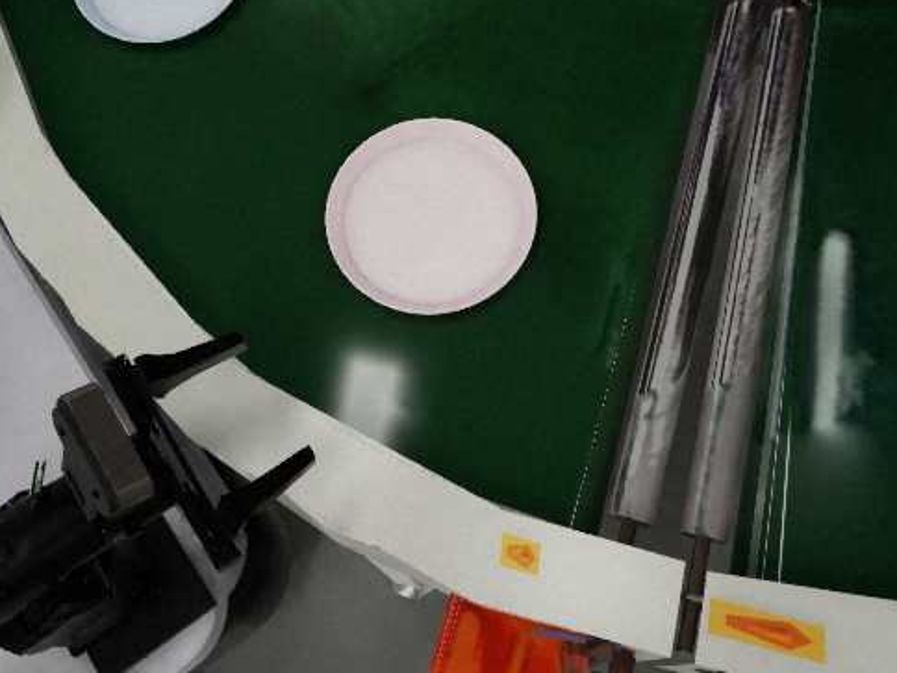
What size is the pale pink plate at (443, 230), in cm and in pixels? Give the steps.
True size ≈ 18.0 cm
Edge pixels: (326, 216), (537, 216)
Size in pixels = 537 - 326 = 211 px
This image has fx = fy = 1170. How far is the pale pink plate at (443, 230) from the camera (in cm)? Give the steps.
Depth = focal length × true size / size in pixels = 1170 × 18.0 / 211 = 99.8 cm
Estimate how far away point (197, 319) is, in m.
1.017
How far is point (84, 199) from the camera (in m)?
1.035
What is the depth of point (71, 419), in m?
0.711
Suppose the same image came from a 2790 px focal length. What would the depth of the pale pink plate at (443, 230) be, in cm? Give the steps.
Depth = focal length × true size / size in pixels = 2790 × 18.0 / 211 = 238.0 cm
